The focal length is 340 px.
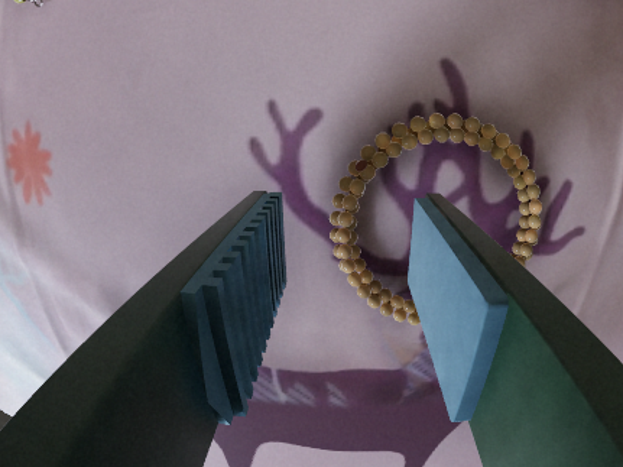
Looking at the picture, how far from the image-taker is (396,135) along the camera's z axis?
3.25 inches

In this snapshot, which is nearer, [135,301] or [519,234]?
[135,301]

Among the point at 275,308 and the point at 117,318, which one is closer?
the point at 117,318

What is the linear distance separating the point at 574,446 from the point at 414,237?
61mm

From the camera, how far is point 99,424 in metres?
0.020

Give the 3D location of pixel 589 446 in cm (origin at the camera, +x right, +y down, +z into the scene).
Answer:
(2.1, 1.7, 1.6)

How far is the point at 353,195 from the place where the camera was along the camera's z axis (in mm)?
90

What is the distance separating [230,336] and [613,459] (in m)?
0.043

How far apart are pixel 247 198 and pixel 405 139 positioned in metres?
0.042

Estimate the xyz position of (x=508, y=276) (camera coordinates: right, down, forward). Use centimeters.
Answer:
(2.4, 0.6, 3.8)

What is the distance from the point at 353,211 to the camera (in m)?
0.093

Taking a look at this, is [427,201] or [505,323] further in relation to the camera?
[427,201]

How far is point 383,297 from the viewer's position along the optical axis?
0.328 feet

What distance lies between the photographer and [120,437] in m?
0.023

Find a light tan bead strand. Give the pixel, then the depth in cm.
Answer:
(412,136), 8.2 cm

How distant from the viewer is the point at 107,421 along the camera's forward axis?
0.022 metres

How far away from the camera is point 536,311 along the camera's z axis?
0.030 m

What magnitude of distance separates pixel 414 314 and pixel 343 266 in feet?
0.094
